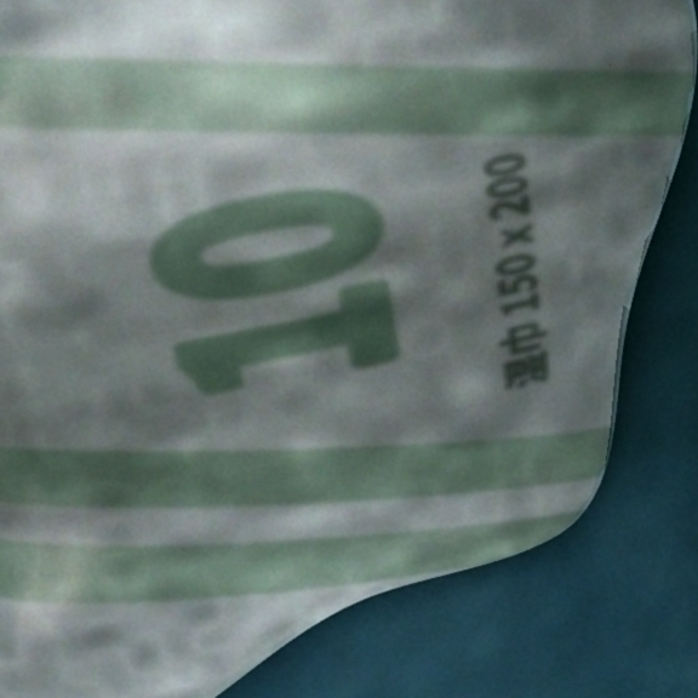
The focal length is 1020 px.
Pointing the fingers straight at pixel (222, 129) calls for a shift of 1 centimetre left and 4 centimetres up.
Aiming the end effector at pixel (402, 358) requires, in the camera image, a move up.
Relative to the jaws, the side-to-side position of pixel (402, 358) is 1 centimetre right.
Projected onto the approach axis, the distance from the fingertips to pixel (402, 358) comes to 1 centimetre.
